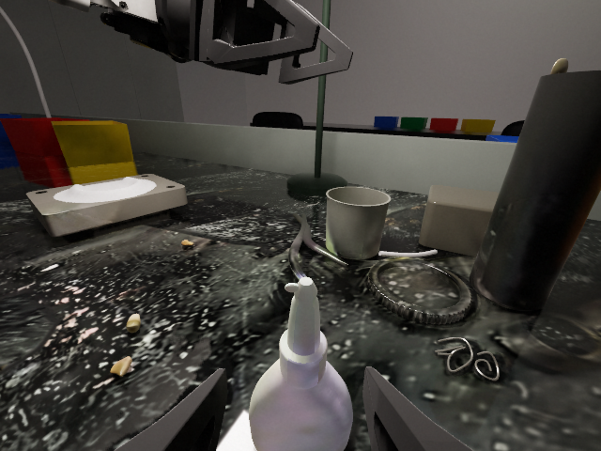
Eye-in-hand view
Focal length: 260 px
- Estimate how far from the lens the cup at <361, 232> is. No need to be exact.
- 23cm
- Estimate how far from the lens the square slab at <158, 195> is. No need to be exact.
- 31cm
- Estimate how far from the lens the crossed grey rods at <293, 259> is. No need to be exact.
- 22cm
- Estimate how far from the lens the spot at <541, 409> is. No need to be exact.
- 13cm
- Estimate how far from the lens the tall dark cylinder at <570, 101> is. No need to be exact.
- 14cm
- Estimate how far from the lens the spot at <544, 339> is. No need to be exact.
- 17cm
